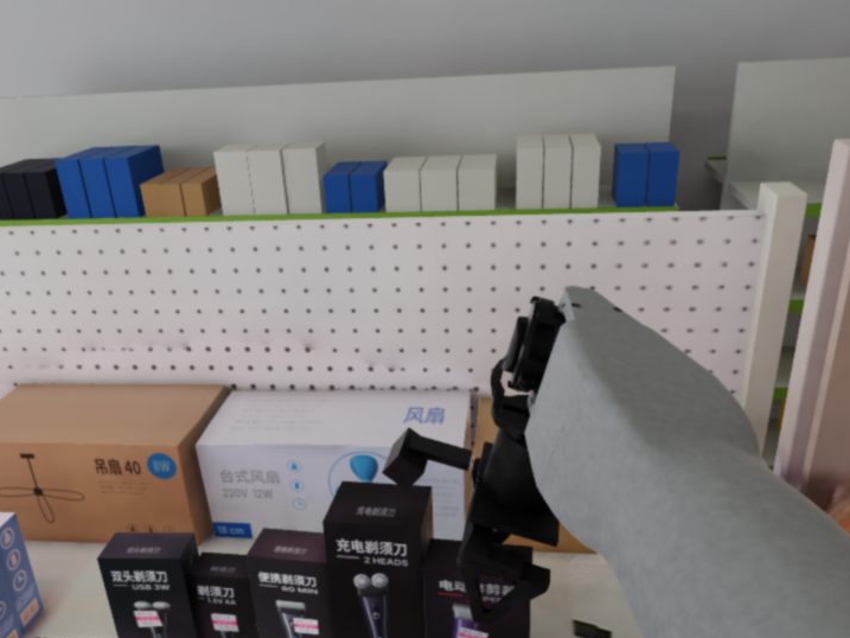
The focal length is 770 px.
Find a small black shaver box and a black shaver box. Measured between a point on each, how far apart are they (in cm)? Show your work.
Small black shaver box: at (235, 611), depth ≈ 70.2 cm
Black shaver box: at (142, 605), depth ≈ 70.7 cm
Difference across the image ≈ 8.6 cm
Depth difference = 70.7 - 70.2 = 0.5 cm
Straight-line distance = √(difference across the image² + depth difference²) = √(8.6² + 0.5²) = 8.6 cm
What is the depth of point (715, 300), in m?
0.828
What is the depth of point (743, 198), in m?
2.213
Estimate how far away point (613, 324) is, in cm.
48.0
